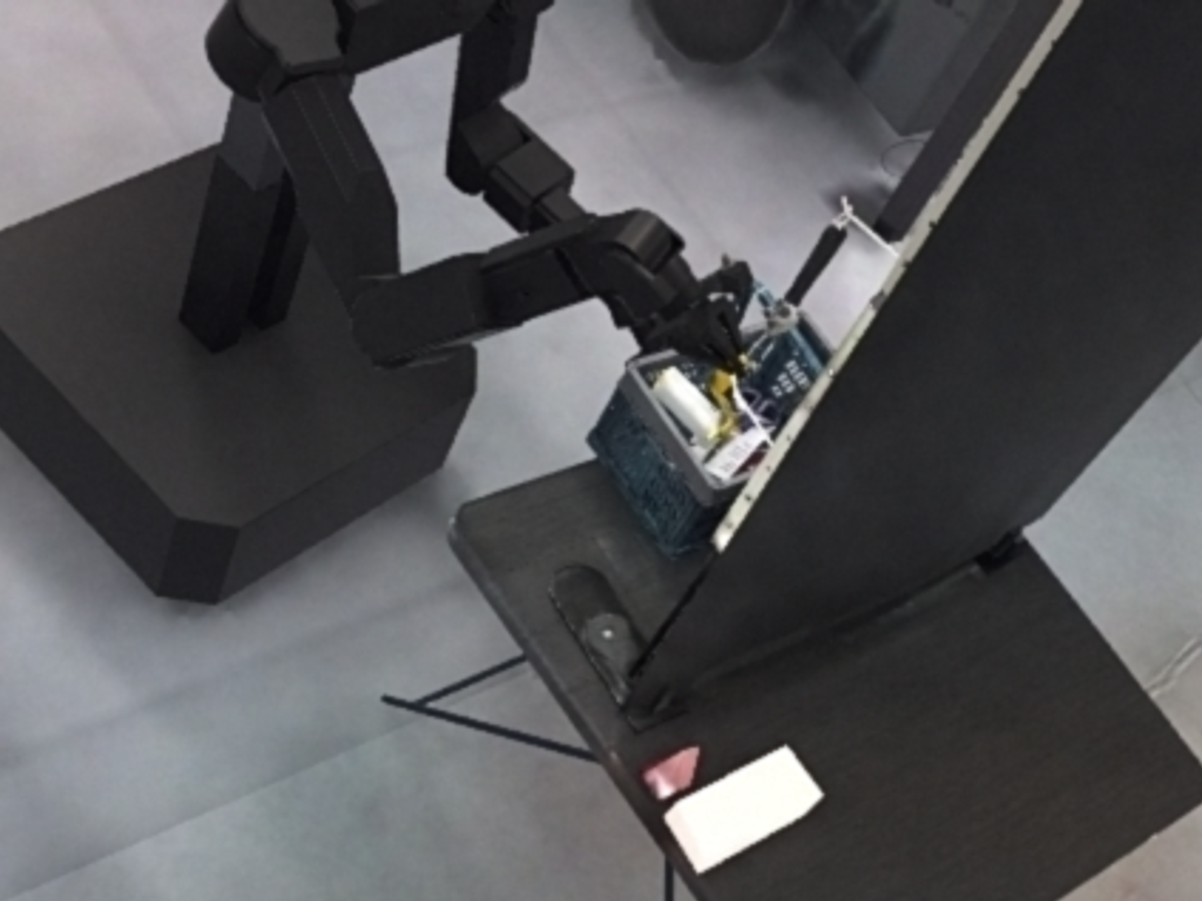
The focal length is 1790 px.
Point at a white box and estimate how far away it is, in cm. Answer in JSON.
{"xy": [774, 791], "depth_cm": 200.7}
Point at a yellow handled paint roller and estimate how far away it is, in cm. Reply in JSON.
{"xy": [686, 407], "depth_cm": 200.6}
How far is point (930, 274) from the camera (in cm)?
148.1
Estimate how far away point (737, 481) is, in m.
2.099
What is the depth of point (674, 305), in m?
1.877
